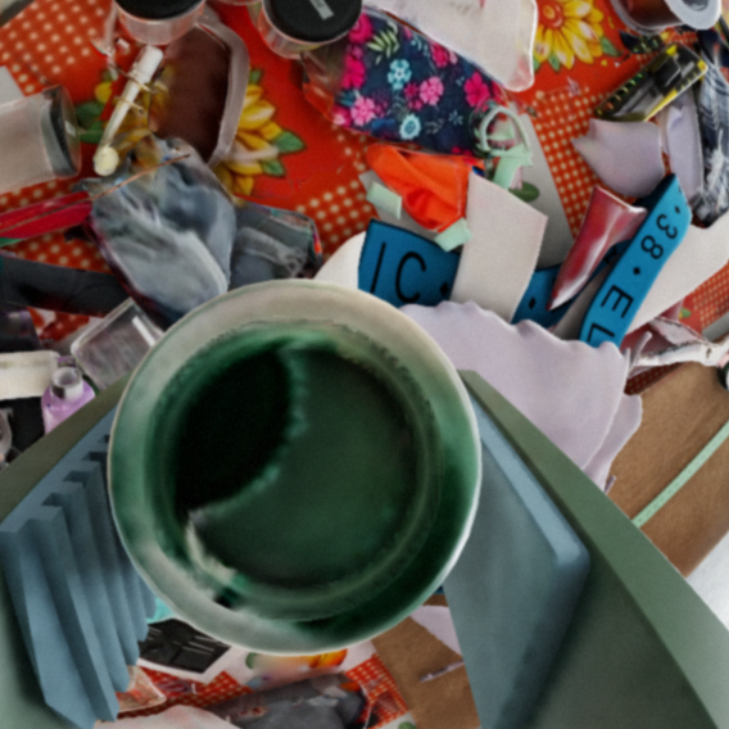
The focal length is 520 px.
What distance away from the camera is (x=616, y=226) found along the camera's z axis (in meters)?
0.267

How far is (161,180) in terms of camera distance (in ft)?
0.678

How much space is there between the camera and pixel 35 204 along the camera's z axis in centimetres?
19.3

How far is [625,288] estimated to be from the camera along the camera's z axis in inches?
11.24

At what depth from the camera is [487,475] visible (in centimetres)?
5.0

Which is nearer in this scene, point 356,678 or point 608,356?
point 608,356

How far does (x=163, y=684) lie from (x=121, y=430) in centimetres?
37.4

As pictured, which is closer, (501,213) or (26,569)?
(26,569)

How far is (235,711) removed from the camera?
12.20 inches

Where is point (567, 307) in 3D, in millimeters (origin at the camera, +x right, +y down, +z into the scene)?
(125, -38, 307)

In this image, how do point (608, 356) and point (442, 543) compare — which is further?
point (608, 356)

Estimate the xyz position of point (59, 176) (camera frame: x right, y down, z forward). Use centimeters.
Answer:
(-12.2, -8.3, 18.2)

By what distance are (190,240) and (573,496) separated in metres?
0.199

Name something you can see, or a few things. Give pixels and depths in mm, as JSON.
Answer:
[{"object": "white fabric strip", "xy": [493, 284], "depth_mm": 280}, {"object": "thin white stick", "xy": [149, 62], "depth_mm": 196}]

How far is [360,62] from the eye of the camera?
20.9 cm

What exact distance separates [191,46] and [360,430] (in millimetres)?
238

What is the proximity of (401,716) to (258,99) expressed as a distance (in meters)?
0.490

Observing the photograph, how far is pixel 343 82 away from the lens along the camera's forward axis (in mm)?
209
